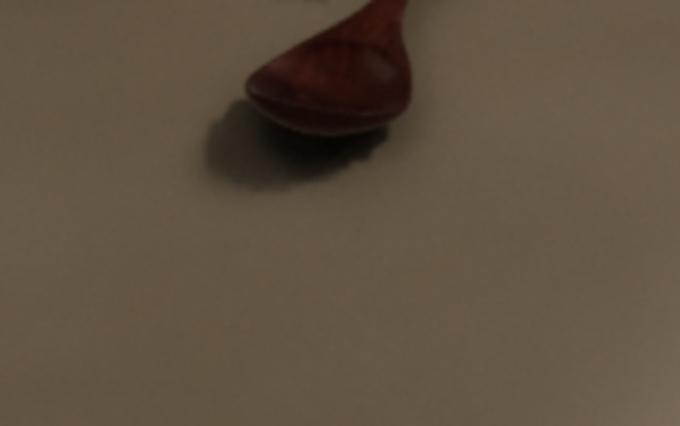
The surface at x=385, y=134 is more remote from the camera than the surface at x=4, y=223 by 1.1 in.
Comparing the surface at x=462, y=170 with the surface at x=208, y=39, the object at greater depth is the surface at x=208, y=39.
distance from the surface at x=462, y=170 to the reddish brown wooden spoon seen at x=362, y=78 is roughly 1.6 in
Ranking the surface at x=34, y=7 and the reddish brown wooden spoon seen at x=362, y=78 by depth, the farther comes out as the surface at x=34, y=7.
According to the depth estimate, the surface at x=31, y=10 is 10.0 in from the camera.
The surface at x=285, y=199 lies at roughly 7.3 in from the camera.
